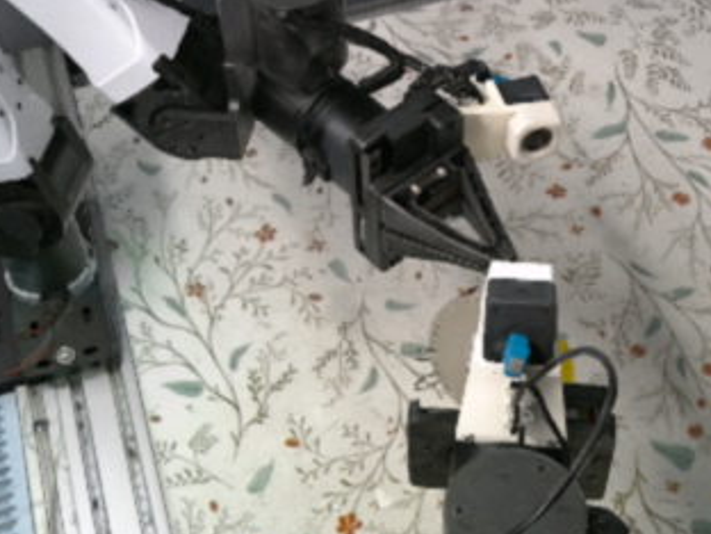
From the viewpoint of this photo, point (x=698, y=174) is 96 cm away.
Comparing point (x=491, y=245) with point (x=249, y=229), the nearer to the camera is point (x=491, y=245).
Relative to the camera, point (x=249, y=268) sits at a depth of 93 cm.
Comparing point (x=213, y=393) and point (x=283, y=128), the more distant object is point (x=213, y=393).
